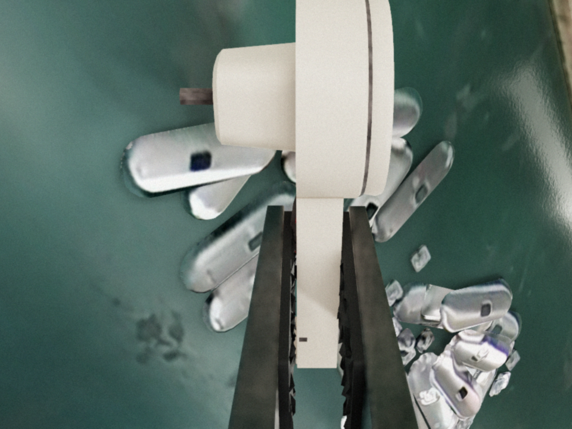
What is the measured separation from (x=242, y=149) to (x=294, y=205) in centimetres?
7.2

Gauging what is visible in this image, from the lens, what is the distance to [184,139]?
217 millimetres

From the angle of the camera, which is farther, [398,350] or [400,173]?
[400,173]

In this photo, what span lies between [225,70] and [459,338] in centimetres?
23.2

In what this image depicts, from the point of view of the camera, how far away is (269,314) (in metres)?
0.133

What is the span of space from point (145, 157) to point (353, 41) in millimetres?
101

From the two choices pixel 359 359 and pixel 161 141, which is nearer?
pixel 359 359

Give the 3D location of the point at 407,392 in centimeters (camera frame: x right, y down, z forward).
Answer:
(2.1, 3.0, 11.6)

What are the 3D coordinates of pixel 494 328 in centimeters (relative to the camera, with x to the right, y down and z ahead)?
(10.6, 5.8, 35.0)

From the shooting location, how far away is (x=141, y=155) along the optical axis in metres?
0.211

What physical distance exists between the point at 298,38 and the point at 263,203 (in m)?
0.120

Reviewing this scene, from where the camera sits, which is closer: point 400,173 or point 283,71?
point 283,71

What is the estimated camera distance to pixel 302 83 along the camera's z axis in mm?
127

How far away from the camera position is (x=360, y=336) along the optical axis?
5.06 inches

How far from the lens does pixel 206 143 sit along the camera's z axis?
0.721 ft

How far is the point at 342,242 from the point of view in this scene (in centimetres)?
15.5

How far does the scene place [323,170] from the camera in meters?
0.135
